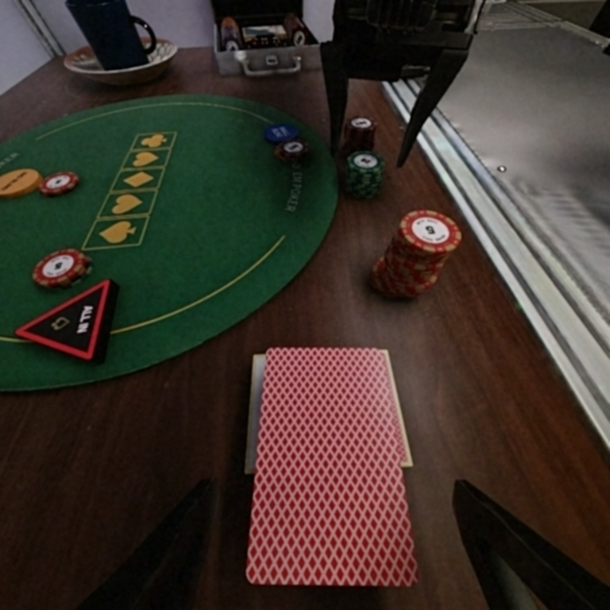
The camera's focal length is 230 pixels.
### if the hand moves 0.2 m straight ahead, does it still fall short of the poker chip seen at 293,150
Return a boolean.
True

### if the hand moves 0.08 m straight ahead, does it still fall short of the point at 596,426
Return a boolean.
False

### if the hand moves 0.17 m straight ahead, does it still fall short of the blue round blind button seen at 288,130
Return a boolean.
True

